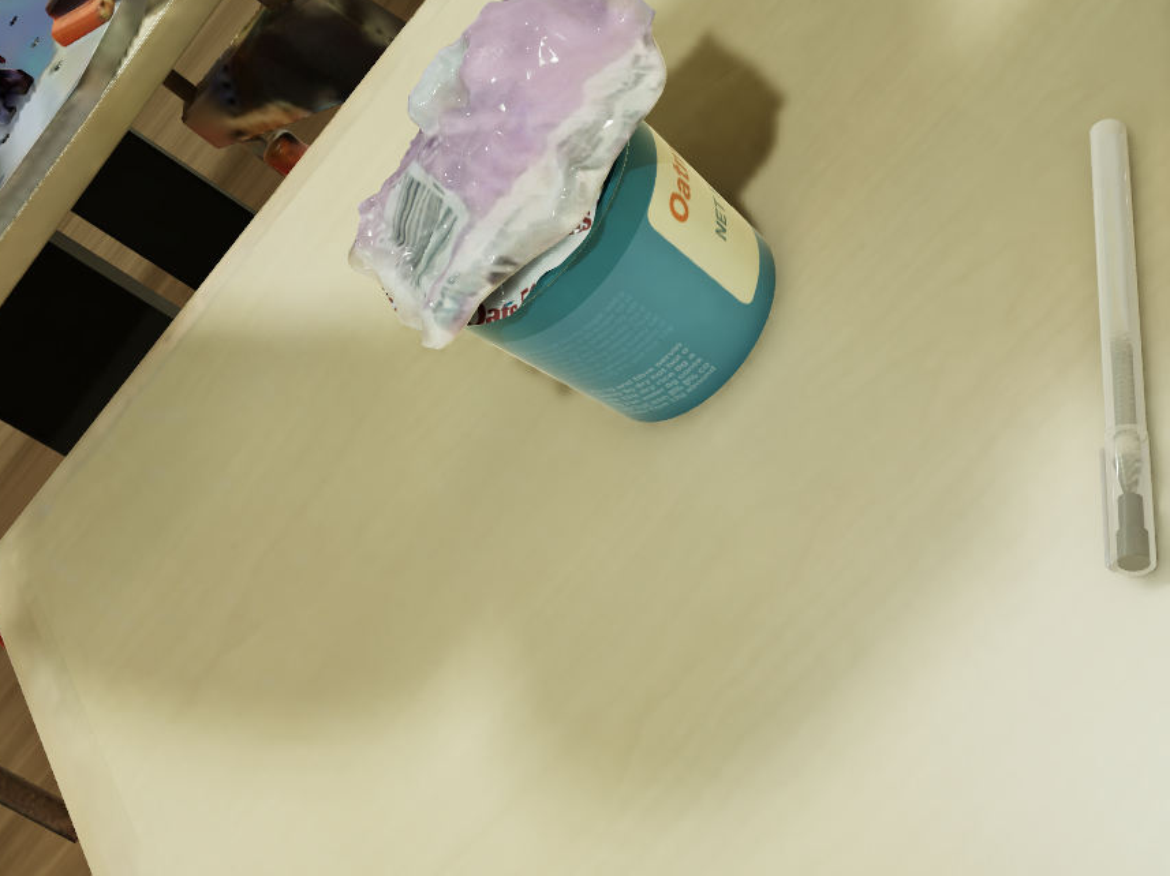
So how long's the purple plastic wrapper at <498, 119>, in cm? No need to be exact. Format: JSON -> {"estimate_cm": 12}
I'm about to grab the purple plastic wrapper at <498, 119>. How wide is it, in cm? No need to be exact. Format: JSON -> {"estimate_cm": 6}
